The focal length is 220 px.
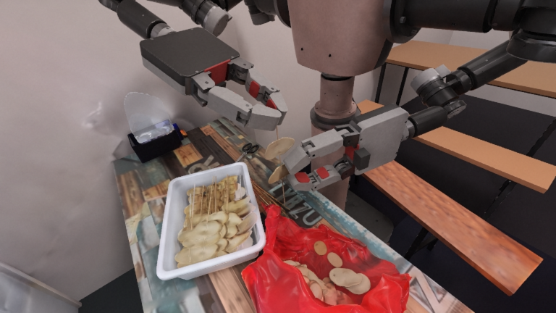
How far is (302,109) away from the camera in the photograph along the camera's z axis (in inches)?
60.03

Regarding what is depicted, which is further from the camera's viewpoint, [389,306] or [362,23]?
[362,23]

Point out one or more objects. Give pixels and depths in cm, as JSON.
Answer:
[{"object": "red plastic bag", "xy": [264, 285], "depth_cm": 44.4}, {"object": "filled skewer", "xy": [199, 248], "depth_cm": 54.4}, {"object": "container", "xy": [157, 132], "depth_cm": 89.3}, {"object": "food slice", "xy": [277, 145], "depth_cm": 42.8}]

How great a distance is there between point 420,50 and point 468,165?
0.942m

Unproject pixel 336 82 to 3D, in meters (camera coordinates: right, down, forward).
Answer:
(0.166, -0.211, 0.632)

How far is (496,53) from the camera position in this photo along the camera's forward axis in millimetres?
492

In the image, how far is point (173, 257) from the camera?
20.96 inches

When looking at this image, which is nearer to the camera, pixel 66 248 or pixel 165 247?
pixel 165 247

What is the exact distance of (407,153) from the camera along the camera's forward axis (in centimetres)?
183.7

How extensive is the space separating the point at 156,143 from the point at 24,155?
41.8cm

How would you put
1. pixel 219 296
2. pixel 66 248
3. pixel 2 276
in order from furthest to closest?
pixel 66 248, pixel 2 276, pixel 219 296

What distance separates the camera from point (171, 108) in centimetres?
100.7

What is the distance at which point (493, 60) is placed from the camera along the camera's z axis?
0.489 meters

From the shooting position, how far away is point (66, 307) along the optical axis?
3.577ft

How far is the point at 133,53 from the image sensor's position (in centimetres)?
83.4

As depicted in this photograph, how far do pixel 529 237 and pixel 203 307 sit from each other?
1.715 m

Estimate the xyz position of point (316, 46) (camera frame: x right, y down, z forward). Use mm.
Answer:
(96, -280, 563)

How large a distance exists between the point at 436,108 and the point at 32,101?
1195mm
